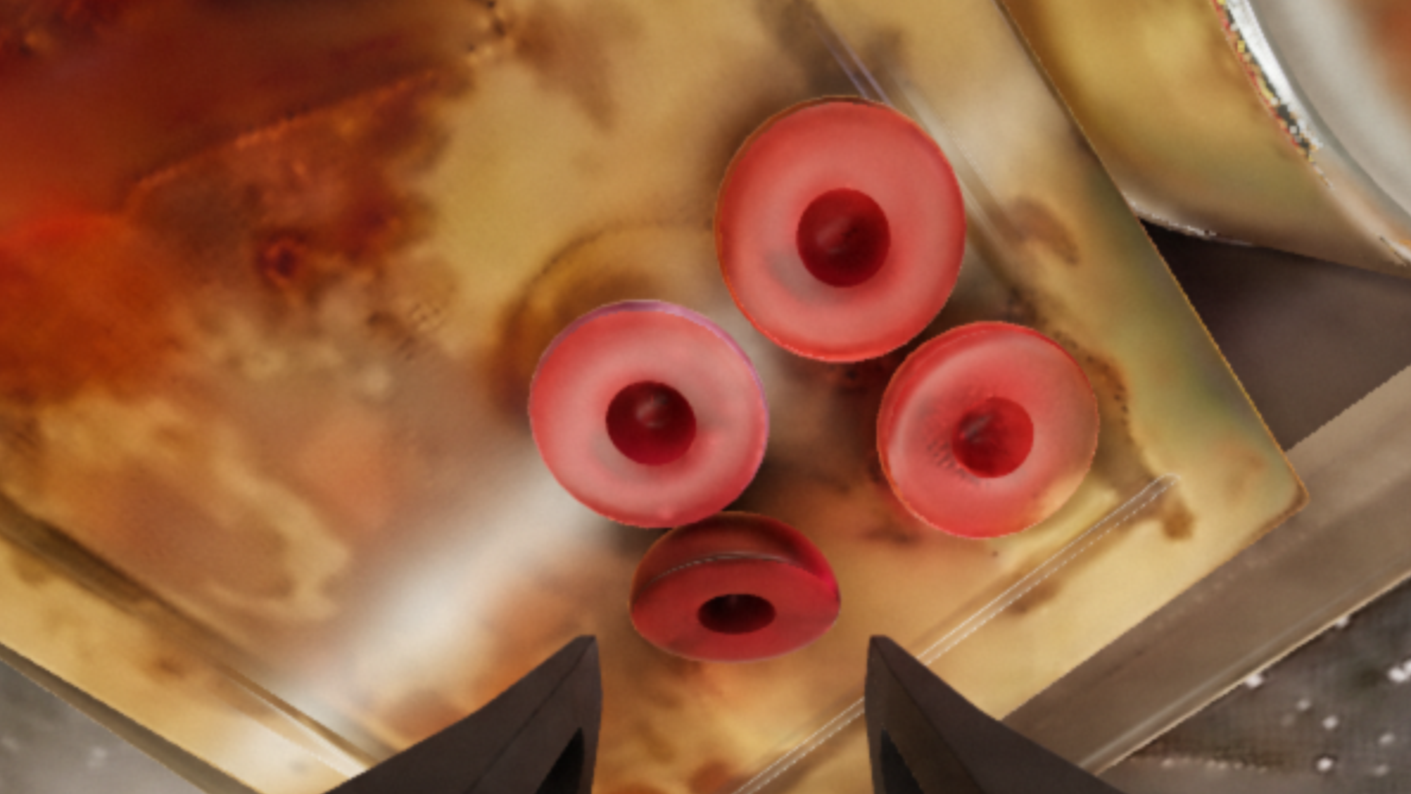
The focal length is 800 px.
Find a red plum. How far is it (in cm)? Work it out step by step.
Location: (640, 455)
Edge pixels: (563, 328), (733, 499)
Size in the image = sqrt((733 - 563)^2 + (499 - 328)^2) = 241 px
Physical size: about 3.6 cm
Depth = focal length * physical size / size in the image = 800 * 3.6 / 241 = 12.0 cm
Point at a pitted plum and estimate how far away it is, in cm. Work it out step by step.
Location: (730, 597)
Edge pixels: (629, 587), (840, 587)
Size in the image = 840 - 629 = 211 px
Physical size: about 3.4 cm
Depth = focal length * physical size / size in the image = 800 * 3.4 / 211 = 12.9 cm
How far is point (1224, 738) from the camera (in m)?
0.206
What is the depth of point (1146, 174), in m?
0.122
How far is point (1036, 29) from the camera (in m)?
0.115
